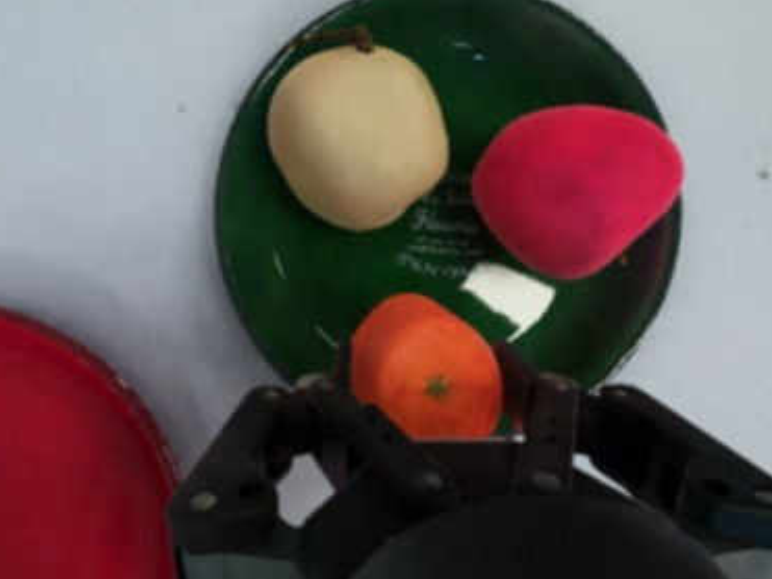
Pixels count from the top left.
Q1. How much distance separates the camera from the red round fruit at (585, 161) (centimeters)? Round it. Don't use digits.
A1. Eighteen centimetres.

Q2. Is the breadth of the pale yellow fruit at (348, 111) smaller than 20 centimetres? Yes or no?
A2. Yes.

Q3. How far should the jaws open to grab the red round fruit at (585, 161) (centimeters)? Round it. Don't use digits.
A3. Seven centimetres.

